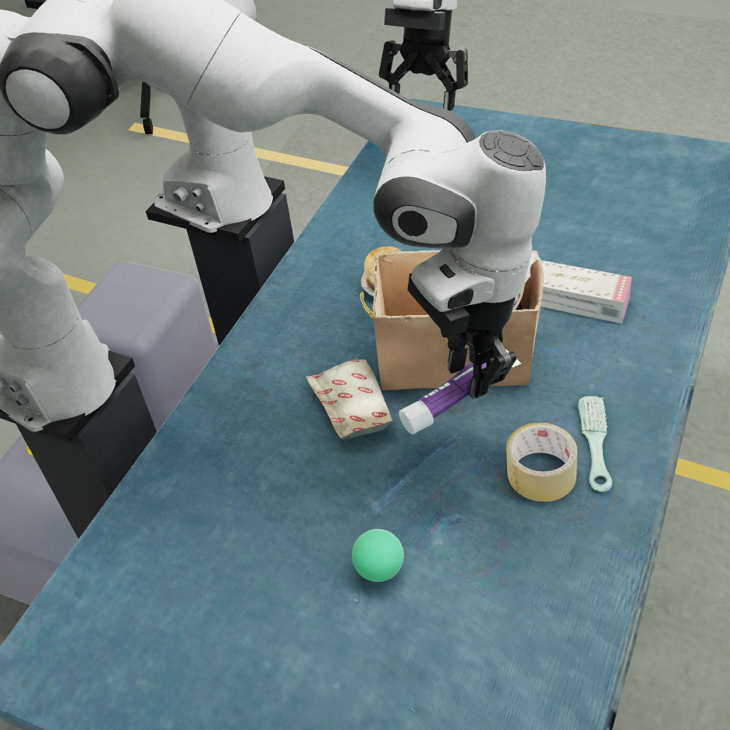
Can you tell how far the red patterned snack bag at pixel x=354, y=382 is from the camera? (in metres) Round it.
1.4 m
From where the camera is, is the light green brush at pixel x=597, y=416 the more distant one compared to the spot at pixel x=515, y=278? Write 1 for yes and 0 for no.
1
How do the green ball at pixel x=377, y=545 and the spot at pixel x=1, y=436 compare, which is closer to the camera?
The green ball at pixel x=377, y=545
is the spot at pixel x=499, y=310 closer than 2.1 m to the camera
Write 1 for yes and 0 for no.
1
